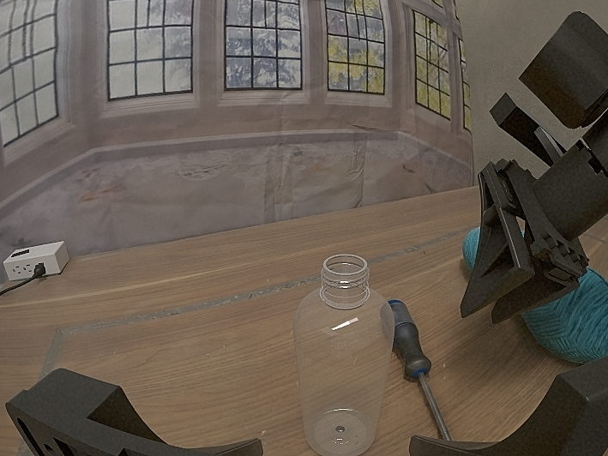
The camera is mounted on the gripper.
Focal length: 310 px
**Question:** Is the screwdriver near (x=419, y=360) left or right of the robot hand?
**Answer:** right

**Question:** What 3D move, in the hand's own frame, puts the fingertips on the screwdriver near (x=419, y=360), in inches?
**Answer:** right 3.3 in / down 1.9 in / forward 5.6 in

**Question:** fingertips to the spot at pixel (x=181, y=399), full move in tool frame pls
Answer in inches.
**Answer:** left 5.8 in / down 3.5 in / forward 4.4 in

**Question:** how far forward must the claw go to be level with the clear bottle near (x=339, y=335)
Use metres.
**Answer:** around 0.037 m

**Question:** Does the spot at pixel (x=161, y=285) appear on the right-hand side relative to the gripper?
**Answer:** no

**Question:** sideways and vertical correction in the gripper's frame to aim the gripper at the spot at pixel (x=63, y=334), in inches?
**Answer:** left 14.5 in / down 3.2 in

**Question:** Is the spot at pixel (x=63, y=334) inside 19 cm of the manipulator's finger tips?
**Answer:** no

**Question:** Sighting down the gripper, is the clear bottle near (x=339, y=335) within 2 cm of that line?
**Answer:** no

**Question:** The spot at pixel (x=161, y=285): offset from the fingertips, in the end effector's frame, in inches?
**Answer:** left 10.8 in / down 2.0 in / forward 12.7 in

